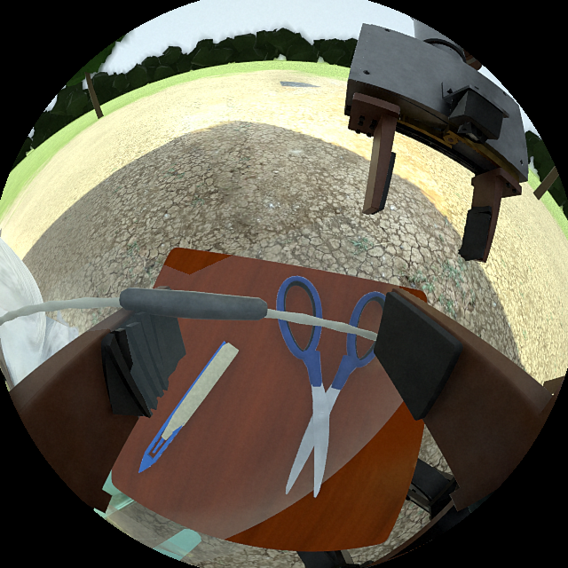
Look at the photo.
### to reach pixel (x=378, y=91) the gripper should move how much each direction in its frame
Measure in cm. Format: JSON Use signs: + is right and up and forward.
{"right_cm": 5.6, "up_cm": 11.8, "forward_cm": 4.0}

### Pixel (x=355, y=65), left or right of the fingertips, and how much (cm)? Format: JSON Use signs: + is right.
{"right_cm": 4.4}

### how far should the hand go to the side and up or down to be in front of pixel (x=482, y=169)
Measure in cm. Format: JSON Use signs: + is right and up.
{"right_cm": 15.0, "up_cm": 9.0}

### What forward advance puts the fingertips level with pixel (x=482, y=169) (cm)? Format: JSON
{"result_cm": 4.2}

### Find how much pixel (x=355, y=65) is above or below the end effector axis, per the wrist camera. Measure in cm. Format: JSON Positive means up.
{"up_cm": 13.7}

